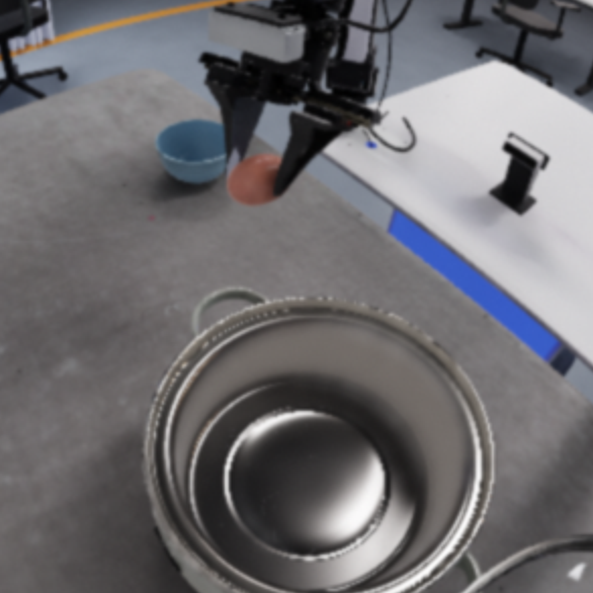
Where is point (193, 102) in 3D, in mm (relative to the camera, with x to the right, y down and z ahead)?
(-188, -359, 838)

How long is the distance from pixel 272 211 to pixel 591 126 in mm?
816

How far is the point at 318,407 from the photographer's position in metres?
0.42

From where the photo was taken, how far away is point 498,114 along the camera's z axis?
0.91 meters

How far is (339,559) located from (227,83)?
381 mm

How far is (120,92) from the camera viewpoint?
2.780ft

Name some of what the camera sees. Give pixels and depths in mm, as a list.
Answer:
- grey-green pot (282, 436): 398 mm
- reddish-brown egg (249, 173): 388 mm
- blue bowl (205, 138): 706 mm

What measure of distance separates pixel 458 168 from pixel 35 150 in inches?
27.74

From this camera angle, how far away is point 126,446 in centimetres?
42.0

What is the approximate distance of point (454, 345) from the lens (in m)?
0.54

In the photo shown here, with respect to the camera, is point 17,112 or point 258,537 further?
point 17,112

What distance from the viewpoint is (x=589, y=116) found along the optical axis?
97.0cm

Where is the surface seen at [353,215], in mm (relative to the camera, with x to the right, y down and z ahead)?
(79, -111, 668)

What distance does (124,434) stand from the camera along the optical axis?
42.7 cm

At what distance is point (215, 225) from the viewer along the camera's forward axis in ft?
2.05

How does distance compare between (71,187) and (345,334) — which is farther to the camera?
(71,187)

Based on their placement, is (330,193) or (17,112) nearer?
(330,193)

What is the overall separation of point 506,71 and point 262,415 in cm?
108.9
